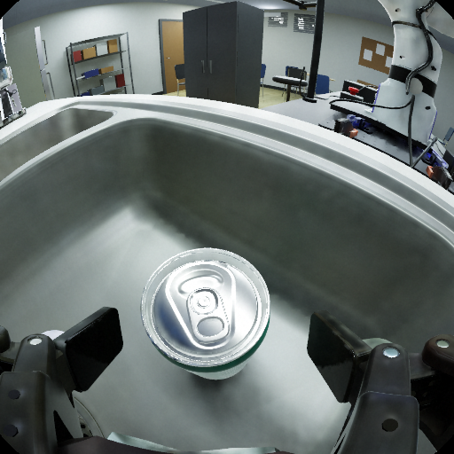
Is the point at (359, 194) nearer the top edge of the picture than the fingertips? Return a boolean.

true

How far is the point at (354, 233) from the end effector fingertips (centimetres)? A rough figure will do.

11 centimetres

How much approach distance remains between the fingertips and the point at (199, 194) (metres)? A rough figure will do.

0.12 metres

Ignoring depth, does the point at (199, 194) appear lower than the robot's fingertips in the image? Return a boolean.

false

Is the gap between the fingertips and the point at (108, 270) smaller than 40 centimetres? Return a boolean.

true

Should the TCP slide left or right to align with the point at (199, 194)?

left

